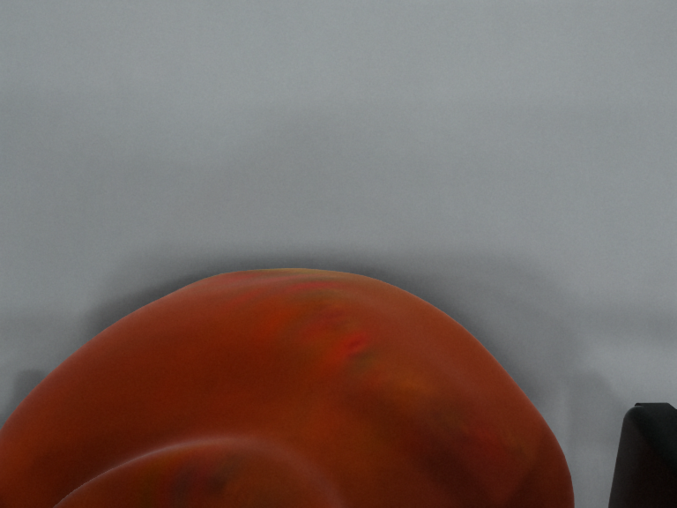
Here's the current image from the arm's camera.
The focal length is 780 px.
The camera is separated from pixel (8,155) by 16.1 centimeters.
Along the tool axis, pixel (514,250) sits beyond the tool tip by 5.3 centimeters.
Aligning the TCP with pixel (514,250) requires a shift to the right.
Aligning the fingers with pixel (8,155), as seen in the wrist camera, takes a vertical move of 2.6 centimeters up.
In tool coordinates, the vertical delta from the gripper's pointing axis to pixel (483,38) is 4.7 centimeters up.
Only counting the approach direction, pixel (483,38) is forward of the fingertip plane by 7.8 centimeters.
